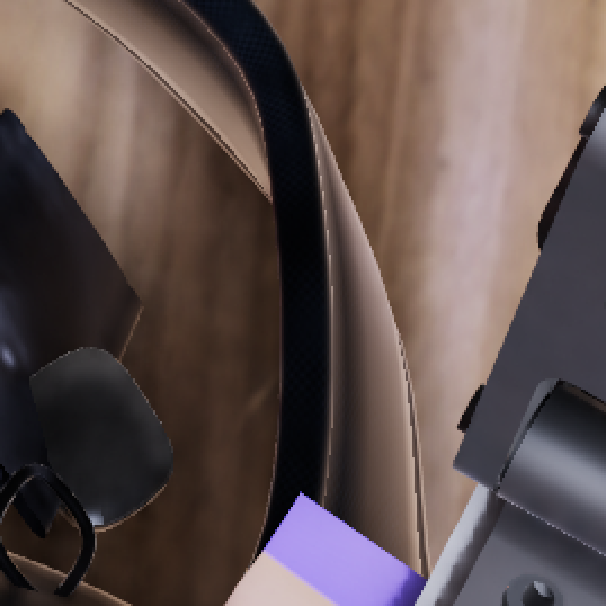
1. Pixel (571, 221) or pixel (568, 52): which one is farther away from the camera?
pixel (568, 52)
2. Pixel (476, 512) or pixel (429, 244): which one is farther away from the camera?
pixel (429, 244)
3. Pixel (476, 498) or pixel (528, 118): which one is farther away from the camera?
pixel (528, 118)
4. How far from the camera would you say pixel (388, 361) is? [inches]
29.8 in
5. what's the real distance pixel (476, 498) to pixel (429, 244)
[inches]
10.4 in
